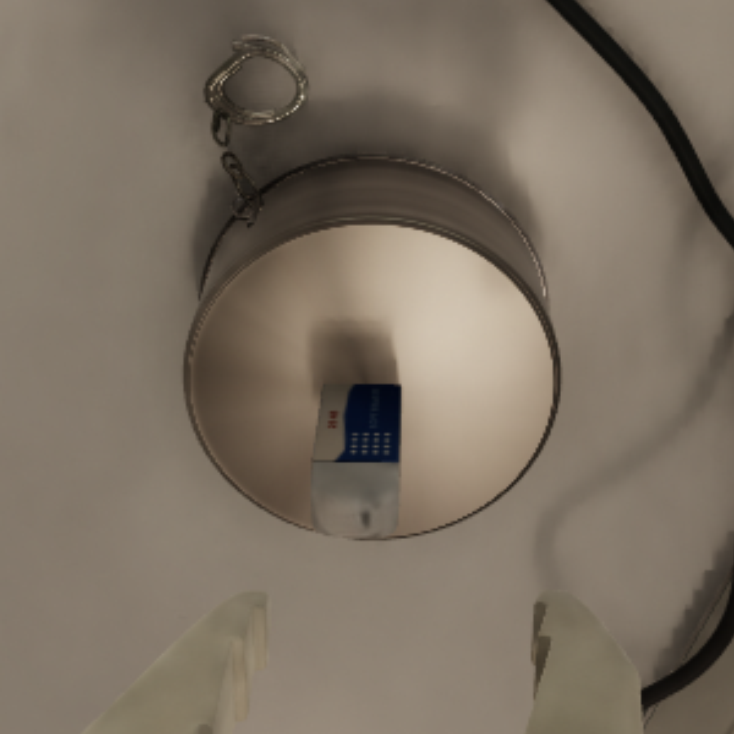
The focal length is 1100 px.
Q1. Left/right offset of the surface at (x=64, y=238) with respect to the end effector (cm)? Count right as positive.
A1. -6.8

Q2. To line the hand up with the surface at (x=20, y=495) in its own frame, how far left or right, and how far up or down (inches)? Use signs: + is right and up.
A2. [-3.5, -1.4]

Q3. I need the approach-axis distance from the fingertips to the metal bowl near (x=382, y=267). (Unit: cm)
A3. 5.7

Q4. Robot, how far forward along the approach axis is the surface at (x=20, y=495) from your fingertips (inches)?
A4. 4.1

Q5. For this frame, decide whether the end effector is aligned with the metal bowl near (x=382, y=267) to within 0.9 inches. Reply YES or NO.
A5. NO

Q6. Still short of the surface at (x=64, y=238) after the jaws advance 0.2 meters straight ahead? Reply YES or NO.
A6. NO

